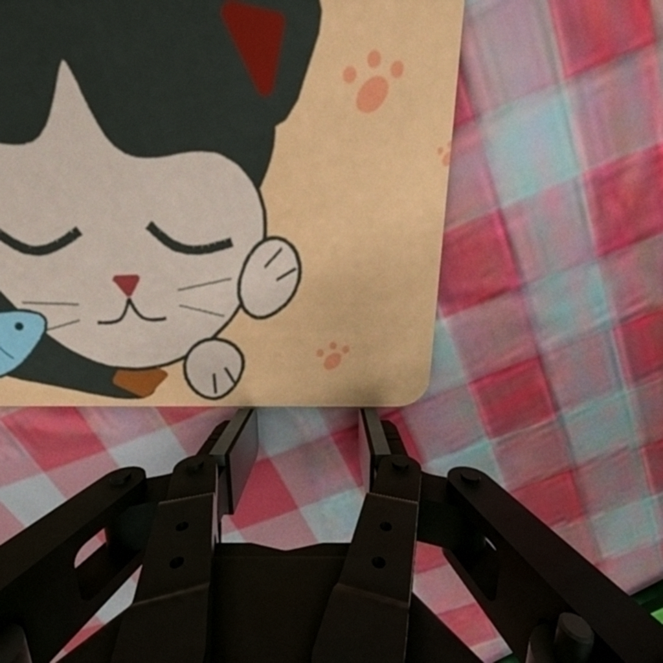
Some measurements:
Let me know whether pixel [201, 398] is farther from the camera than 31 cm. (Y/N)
N

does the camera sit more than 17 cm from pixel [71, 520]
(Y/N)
N

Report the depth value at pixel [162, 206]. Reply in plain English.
The camera is separated from pixel [162, 206] by 11.9 cm.

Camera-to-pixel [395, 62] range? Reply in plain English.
The scene depth at pixel [395, 62] is 10.9 cm.

